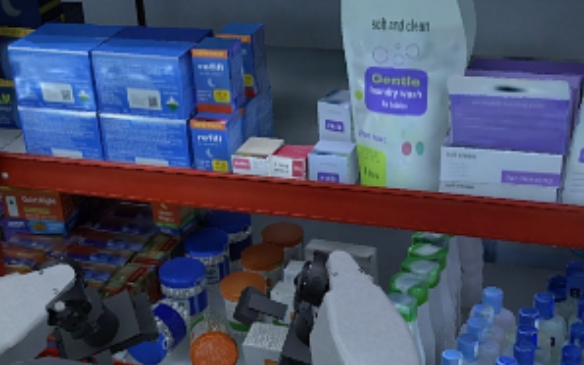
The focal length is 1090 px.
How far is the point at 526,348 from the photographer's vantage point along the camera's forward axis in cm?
135.9

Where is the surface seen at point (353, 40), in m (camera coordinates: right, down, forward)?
(0.068, -0.160, 1.253)

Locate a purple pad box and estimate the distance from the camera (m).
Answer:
(477, 118), 1.196 m

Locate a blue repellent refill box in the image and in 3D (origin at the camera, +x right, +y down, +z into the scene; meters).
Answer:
[216, 150], at (-0.092, -0.039, 1.321)

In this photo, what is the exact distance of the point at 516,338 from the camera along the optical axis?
4.598ft

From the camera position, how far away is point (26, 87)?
54.44 inches

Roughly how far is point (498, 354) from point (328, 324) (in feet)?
1.071

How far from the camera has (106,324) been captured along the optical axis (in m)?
1.343

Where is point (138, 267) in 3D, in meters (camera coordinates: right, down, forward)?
(-0.232, 0.129, 1.630)

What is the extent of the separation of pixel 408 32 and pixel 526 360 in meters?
0.434

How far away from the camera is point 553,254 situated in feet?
5.600

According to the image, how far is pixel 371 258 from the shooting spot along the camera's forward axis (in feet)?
5.384

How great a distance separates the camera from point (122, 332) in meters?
1.372

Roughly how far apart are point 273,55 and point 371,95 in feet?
1.680

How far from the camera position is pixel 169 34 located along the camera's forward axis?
1.361m
